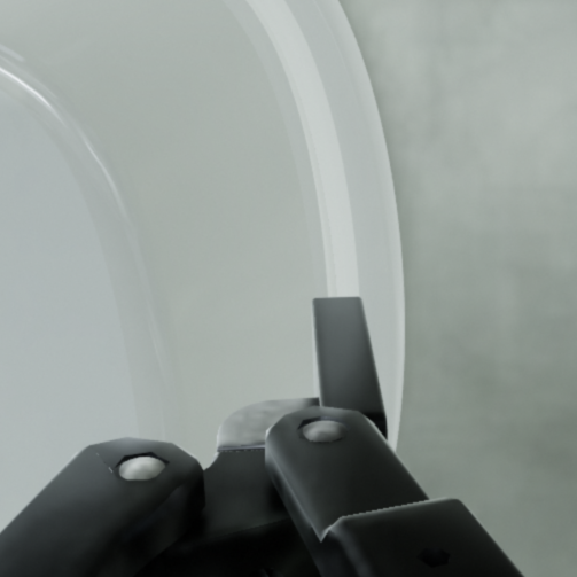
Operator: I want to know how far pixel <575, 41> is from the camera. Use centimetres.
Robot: Roughly 17.7 centimetres from the viewpoint.
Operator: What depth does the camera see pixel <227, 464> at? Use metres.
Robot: The depth is 0.127 metres.
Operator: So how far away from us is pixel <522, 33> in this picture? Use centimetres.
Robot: Looks like 17.9 centimetres.
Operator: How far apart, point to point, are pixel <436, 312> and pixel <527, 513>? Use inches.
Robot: I'd say 1.6 inches.
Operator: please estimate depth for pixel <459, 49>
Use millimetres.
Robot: It's roughly 183 millimetres from the lens.
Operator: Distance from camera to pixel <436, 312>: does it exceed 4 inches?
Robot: Yes
